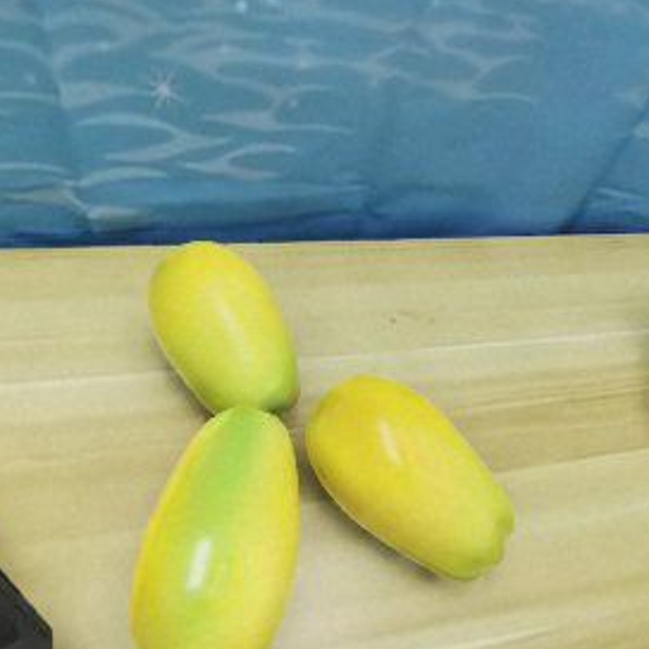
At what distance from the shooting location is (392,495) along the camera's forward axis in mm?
237

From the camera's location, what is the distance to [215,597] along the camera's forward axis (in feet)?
0.65

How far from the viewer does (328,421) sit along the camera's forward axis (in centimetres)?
25.2

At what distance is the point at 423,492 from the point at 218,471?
0.09m

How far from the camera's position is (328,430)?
0.25m

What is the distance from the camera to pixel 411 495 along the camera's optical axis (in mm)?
236

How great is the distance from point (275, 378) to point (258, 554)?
9.0cm

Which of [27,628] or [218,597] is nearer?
[27,628]

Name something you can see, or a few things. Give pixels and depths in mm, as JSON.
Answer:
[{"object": "yellow papaya", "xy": [230, 337], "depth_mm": 275}, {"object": "green tinged papaya", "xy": [227, 495], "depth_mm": 220}]

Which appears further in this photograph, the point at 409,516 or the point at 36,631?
the point at 409,516

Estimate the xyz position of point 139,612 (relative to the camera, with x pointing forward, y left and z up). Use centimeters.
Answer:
(20.5, 6.5, -10.5)

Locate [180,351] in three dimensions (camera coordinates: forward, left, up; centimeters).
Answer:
(28.3, 7.1, -1.4)

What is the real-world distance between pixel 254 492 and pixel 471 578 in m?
0.11

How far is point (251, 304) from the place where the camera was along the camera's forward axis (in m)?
0.28

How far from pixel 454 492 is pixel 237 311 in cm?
13.8

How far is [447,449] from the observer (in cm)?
24.4

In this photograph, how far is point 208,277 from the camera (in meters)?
0.28
